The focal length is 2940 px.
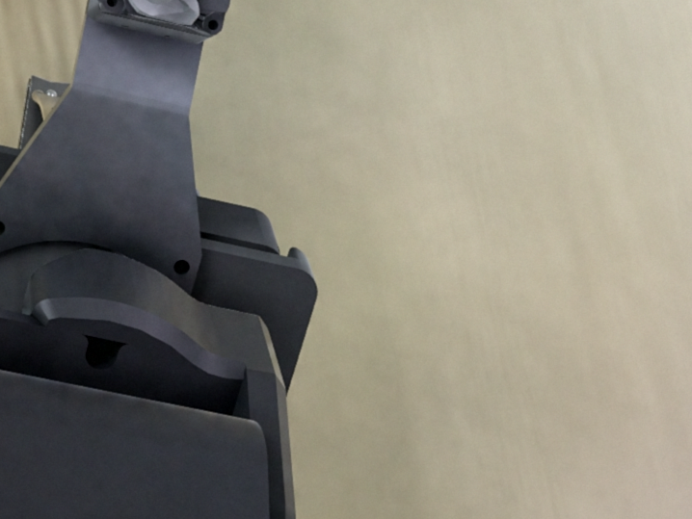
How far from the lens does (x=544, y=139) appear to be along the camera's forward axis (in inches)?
31.86

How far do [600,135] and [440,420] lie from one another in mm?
100

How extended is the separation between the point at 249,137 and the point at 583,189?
9.5 centimetres

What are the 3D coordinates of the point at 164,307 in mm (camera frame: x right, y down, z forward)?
(-36, 10, 585)

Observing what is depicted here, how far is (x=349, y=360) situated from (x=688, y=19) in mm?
152

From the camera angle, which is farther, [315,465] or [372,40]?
[372,40]

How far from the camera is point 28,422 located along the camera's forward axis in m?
0.53

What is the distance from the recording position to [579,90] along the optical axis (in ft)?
2.68

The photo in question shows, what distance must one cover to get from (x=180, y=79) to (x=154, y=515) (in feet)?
0.38

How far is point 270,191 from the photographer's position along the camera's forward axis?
0.78m

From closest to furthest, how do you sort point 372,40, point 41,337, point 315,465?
point 41,337 → point 315,465 → point 372,40

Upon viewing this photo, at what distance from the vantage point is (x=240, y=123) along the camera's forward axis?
2.571ft

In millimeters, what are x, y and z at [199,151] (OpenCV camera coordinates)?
(-39, -29, 777)

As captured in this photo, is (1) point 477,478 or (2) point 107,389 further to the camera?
(1) point 477,478

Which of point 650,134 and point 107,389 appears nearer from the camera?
point 107,389

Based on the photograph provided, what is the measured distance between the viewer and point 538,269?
2.606ft

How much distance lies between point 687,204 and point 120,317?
10.99 inches

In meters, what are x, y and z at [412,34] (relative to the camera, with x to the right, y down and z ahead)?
(0.018, -0.062, 0.809)

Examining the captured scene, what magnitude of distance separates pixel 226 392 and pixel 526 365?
21.2 cm

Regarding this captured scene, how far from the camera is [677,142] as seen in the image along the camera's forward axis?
82.1cm

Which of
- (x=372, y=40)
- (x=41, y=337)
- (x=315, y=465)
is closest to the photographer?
(x=41, y=337)

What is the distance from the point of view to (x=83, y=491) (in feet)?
1.73

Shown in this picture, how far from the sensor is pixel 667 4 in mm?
837
